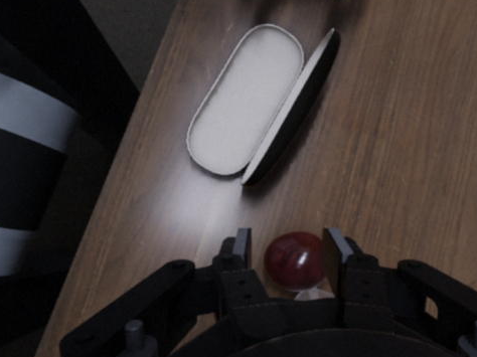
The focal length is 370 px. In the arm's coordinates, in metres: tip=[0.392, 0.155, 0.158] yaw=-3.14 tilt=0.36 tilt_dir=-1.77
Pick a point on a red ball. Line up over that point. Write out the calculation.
Red ball: pixel (301, 248)
Going straight down, the gripper lands at: (260, 242)
Offset right in the picture ≈ 0.032 m
Offset up in the picture ≈ -0.005 m
Picture right, in the arm's axes = (cos(yaw), sin(yaw)) = (cos(-3.14), sin(-3.14)) = (-1.000, -0.002)
Picture up, in the arm's axes = (-sin(yaw), cos(yaw)) = (0.002, -1.000)
Move = offset right × picture right + offset up × picture up = 0.032 × (-1.000, -0.002) + (-0.005) × (0.002, -1.000) = (-0.032, 0.005) m
Target = tip + move = (0.392, 0.155) + (-0.032, 0.005) = (0.360, 0.160) m
Length of the move = √((-0.032)² + 0.005²) = 0.032 m
Lined up before the move (within 0.02 m)? 0.032 ≥ 0.02, so no
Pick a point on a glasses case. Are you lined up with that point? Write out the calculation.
Glasses case: pixel (233, 127)
Going straight down, the gripper lands at: (260, 242)
Offset right in the picture ≈ -0.028 m
Offset up in the picture ≈ 0.116 m
Picture right, in the arm's axes = (cos(yaw), sin(yaw)) = (cos(-3.14), sin(-3.14)) = (-1.000, -0.002)
Picture up, in the arm's axes = (-sin(yaw), cos(yaw)) = (0.002, -1.000)
Move = offset right × picture right + offset up × picture up = -0.028 × (-1.000, -0.002) + 0.116 × (0.002, -1.000) = (0.028, -0.116) m
Target = tip + move = (0.392, 0.155) + (0.028, -0.116) = (0.420, 0.039) m
Length of the move = √(0.028² + (-0.116)²) = 0.119 m
Lined up (within 0.02 m)? 0.119 ≥ 0.02, so no
